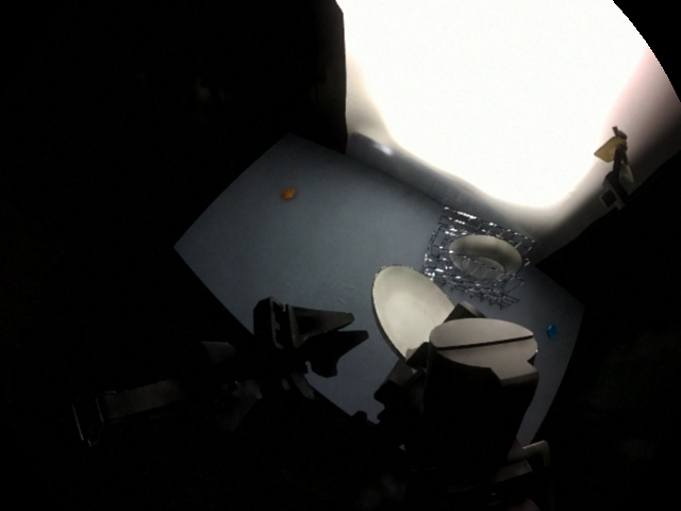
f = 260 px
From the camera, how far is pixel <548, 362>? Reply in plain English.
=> From where the picture was taken, pixel <548, 362> is about 19 inches away.
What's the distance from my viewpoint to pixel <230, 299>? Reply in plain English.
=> From the viewpoint of this photo, pixel <230, 299> is 25 inches away.
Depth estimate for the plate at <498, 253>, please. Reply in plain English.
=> The estimated depth of the plate at <498, 253> from the camera is 18 inches.
